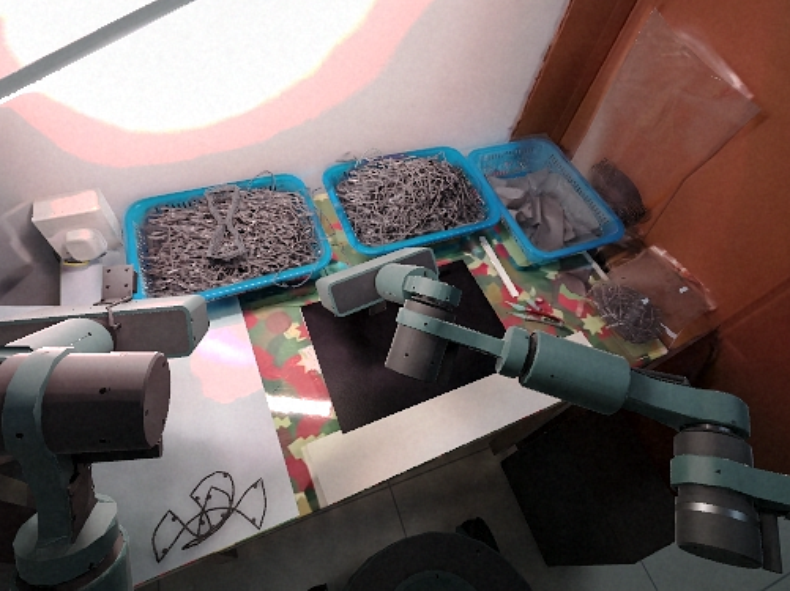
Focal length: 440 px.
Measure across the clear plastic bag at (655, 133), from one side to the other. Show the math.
Actual span ≈ 22.4 cm
Edge pixels: (607, 89), (696, 171)
Apparent span = sqrt((696 - 607)^2 + (171 - 89)^2) = 121 px
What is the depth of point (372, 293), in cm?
57.2
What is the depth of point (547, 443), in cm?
104.3
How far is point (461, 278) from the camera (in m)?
0.770
